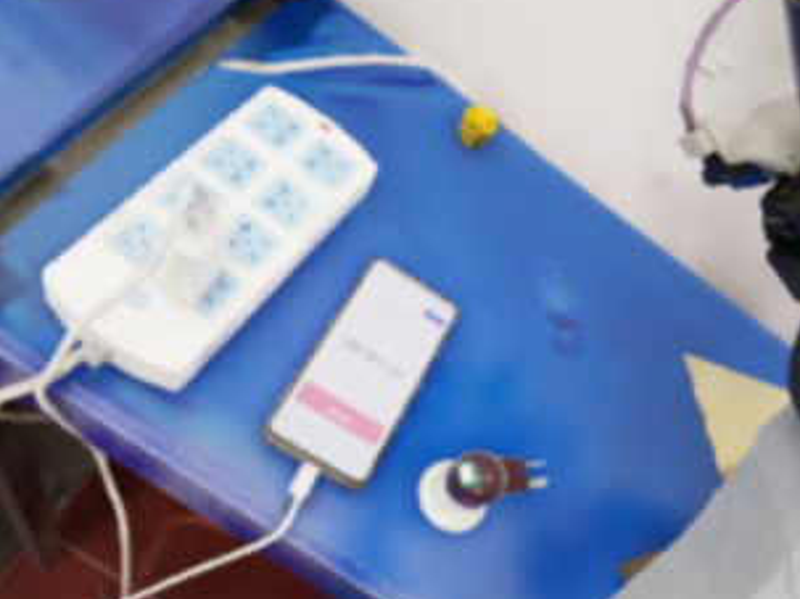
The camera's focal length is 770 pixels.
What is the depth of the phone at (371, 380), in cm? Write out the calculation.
True size: about 7.2 cm
Opposite edges: (317, 345), (409, 405)
Apparent size = sqrt((409 - 317)^2 + (405 - 345)^2) = 110 px
Depth = focal length * true size / apparent size = 770 * 7.2 / 110 = 50.4 cm
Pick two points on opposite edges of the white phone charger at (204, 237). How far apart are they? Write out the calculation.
True size: about 6.4 cm
Opposite edges: (177, 298), (222, 200)
Apparent size = sqrt((222 - 177)^2 + (298 - 200)^2) = 108 px
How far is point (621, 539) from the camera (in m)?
0.554
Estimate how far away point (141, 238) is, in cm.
45.8
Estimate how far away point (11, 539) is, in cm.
102.6
